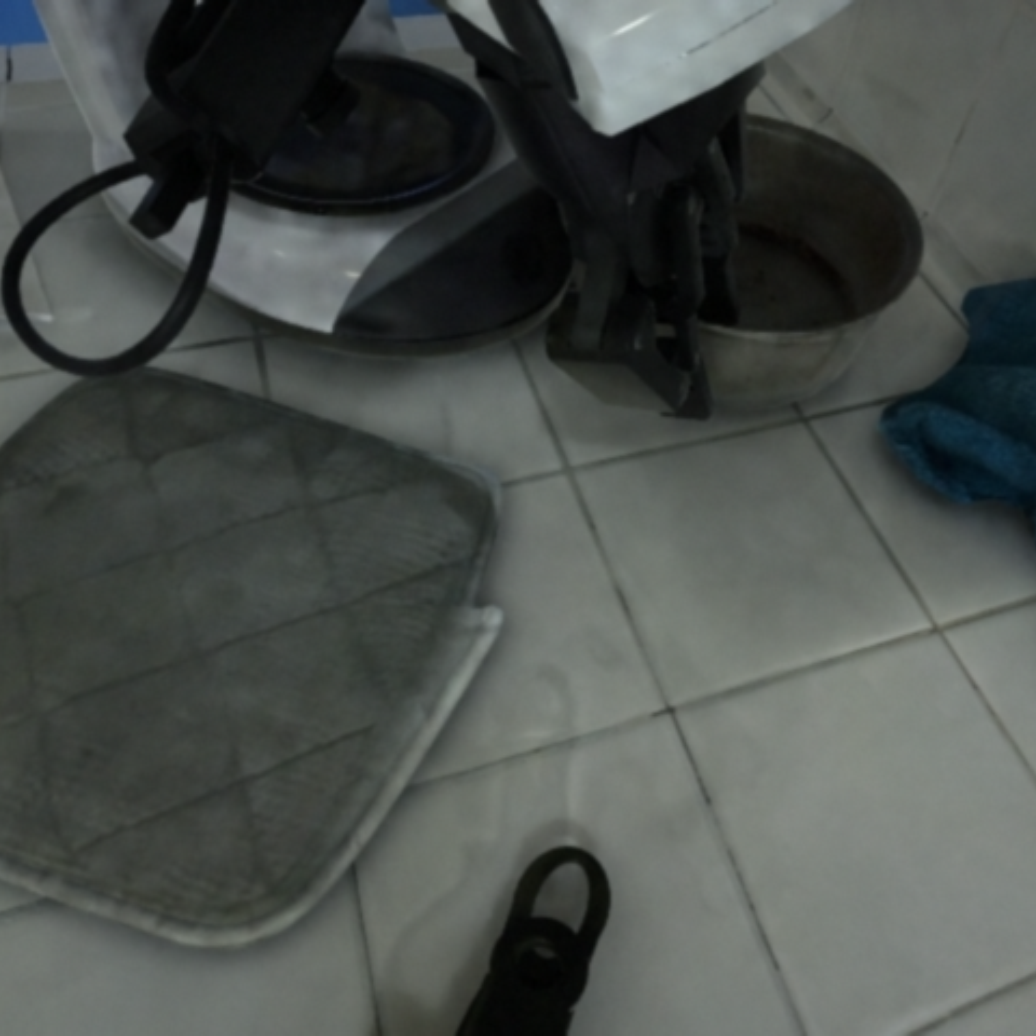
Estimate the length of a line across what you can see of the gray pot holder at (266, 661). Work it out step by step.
Real span ~ 19.2 cm
Edge pixels: (106, 919), (265, 399)
Apparent span = sqrt((265 - 106)**2 + (919 - 399)**2) = 544 px
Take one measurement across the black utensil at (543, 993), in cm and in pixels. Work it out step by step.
Real span ~ 2.2 cm
Edge pixels: (488, 969), (575, 1007)
Apparent span = sqrt((575 - 488)**2 + (1007 - 969)**2) = 95 px
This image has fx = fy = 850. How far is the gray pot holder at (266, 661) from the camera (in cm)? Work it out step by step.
Distance = focal length * real span / apparent span = 850 * 19.2 / 544 = 30.0 cm
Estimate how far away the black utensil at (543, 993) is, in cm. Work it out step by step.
Distance = focal length * real span / apparent span = 850 * 2.2 / 95 = 19.7 cm
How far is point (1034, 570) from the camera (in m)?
0.344
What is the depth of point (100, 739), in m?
0.257
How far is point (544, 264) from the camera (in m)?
0.389
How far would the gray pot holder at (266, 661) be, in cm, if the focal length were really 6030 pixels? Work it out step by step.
Distance = focal length * real span / apparent span = 6030 * 19.2 / 544 = 212.8 cm
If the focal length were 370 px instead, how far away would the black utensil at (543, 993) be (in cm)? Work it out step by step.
Distance = focal length * real span / apparent span = 370 * 2.2 / 95 = 8.6 cm
